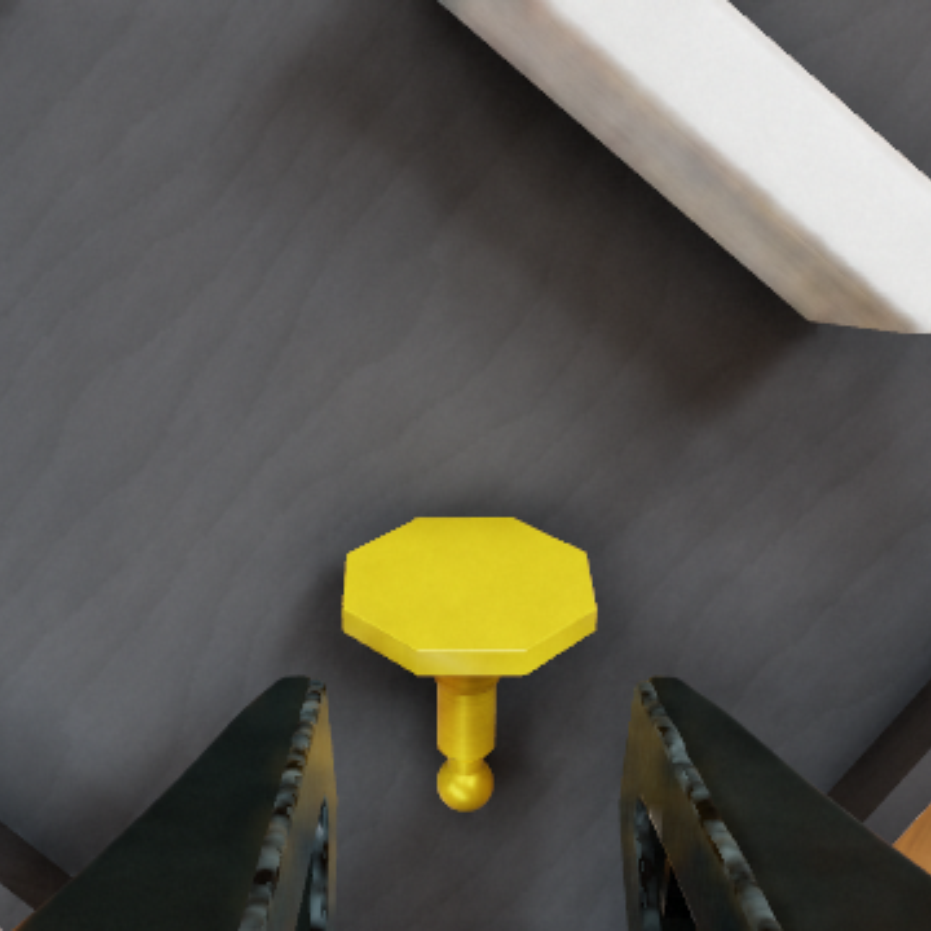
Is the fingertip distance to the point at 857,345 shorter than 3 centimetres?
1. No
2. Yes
1
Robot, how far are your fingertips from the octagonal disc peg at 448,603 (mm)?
14 millimetres.
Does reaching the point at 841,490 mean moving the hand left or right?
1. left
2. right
2
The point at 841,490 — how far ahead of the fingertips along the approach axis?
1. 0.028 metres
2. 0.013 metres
1
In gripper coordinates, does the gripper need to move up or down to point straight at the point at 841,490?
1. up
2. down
1
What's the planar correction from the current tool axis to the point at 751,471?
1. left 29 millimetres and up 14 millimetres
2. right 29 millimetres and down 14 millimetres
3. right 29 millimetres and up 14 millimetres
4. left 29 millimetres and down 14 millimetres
3
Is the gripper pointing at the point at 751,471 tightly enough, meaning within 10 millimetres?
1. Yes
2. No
2
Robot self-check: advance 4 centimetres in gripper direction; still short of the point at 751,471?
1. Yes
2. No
2
